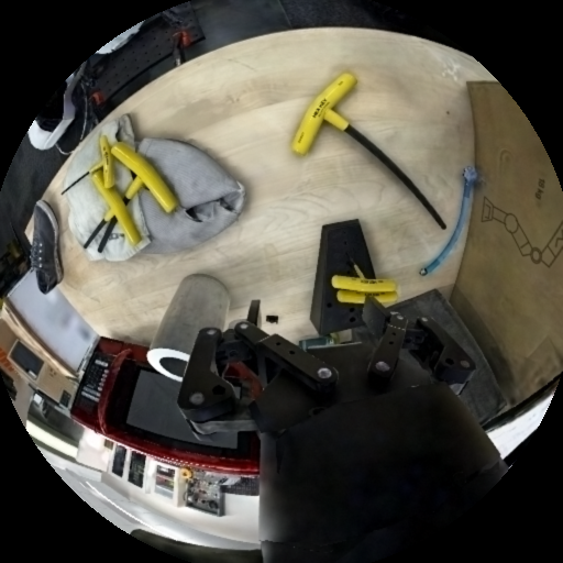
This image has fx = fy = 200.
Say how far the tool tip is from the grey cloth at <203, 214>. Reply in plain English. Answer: My estimate: 17.8cm.
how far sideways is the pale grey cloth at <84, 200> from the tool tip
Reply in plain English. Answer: From here, 32.1cm to the left.
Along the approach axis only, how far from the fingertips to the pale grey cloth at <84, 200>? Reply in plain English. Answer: About 7.1cm.
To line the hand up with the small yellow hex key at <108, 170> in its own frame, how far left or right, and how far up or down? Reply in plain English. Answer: You'd move 24.6cm to the left and 15.2cm up.
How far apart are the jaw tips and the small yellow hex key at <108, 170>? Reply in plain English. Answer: Something like 29.5cm.
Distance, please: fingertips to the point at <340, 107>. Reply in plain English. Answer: Around 23.8cm, I'd say.
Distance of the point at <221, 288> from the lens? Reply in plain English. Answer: About 33.0cm.
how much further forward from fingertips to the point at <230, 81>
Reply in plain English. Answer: Still 7.3cm.
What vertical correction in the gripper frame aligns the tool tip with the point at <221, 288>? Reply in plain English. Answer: It's 4.8cm down.
